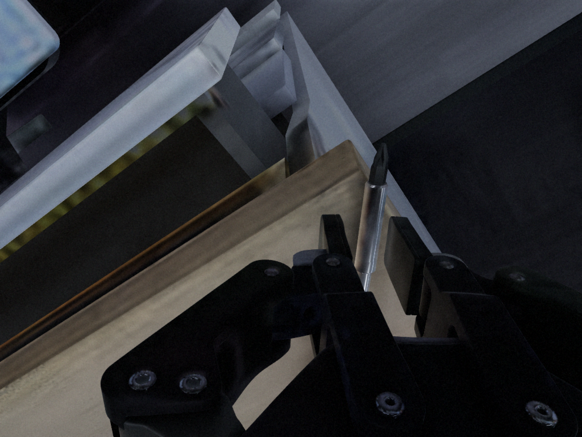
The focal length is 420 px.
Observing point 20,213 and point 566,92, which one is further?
point 566,92

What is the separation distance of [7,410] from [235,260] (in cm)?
19.0

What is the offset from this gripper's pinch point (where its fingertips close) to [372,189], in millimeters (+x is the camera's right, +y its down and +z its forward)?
(4, -19, 1)

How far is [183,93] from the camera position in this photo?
20.6 centimetres

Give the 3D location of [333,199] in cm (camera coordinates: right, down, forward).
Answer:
(1.9, -0.8, 18.5)

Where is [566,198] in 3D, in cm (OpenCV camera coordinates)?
(79.9, -5.8, 121.3)

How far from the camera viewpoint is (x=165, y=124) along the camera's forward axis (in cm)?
24.2

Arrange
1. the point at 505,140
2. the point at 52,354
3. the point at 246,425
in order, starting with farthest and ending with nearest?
the point at 505,140
the point at 246,425
the point at 52,354

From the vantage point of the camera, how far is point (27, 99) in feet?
3.28

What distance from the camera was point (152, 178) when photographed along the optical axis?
1.150 feet

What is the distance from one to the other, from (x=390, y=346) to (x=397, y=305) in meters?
0.14

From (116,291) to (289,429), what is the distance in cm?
20.4

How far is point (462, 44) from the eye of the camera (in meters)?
0.97

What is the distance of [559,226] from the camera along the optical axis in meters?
1.27

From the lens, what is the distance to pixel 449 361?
3.56 inches

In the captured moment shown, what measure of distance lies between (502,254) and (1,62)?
53.94 inches

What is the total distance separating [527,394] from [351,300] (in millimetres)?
39

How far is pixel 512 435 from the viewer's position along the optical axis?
2.79 inches

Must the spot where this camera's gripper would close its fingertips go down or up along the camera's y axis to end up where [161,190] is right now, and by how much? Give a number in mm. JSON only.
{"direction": "up", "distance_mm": 31}

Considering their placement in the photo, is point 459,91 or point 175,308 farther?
point 459,91

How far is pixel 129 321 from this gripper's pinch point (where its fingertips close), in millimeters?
135

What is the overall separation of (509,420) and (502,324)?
2.6 cm

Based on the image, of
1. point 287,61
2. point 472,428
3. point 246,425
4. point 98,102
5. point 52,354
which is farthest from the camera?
point 98,102

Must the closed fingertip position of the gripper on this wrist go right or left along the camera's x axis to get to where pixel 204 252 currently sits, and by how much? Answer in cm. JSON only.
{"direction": "left", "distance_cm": 7.3}

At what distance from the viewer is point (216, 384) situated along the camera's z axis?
81mm

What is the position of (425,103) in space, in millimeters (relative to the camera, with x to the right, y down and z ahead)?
(336, -285, 1042)

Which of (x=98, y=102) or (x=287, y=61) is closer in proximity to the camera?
(x=287, y=61)
